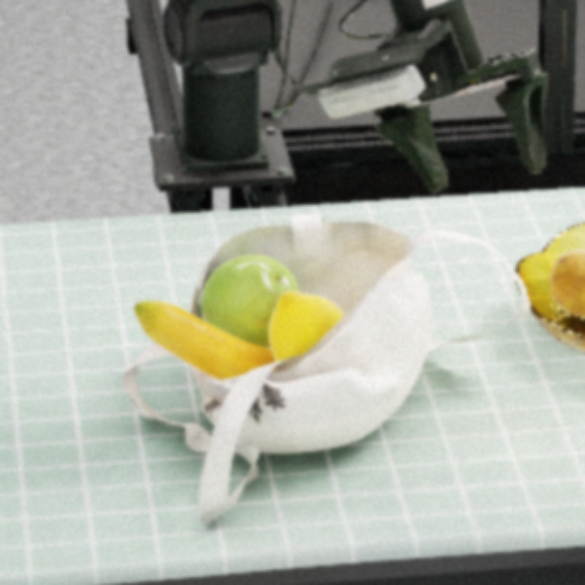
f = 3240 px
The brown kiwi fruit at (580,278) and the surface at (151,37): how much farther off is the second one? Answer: 61 centimeters
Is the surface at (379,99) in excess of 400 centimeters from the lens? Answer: no
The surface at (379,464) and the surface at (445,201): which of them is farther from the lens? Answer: the surface at (445,201)
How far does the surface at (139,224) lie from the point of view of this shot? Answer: 289 centimeters
